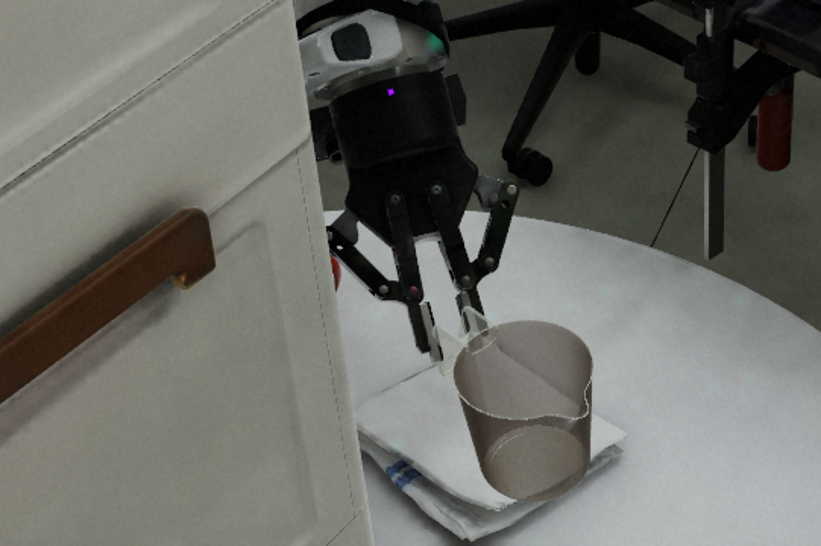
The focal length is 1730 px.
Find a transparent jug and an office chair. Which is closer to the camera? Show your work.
Transparent jug: pixel (534, 411), depth ≈ 107.6 cm
Office chair: pixel (610, 2), depth ≈ 291.6 cm
Compare the depths: 107.6 < 291.6
Answer: transparent jug
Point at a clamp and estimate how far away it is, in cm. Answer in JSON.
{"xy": [735, 97], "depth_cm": 133.3}
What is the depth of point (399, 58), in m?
1.056
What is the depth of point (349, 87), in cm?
107.5
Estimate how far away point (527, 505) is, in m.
1.214
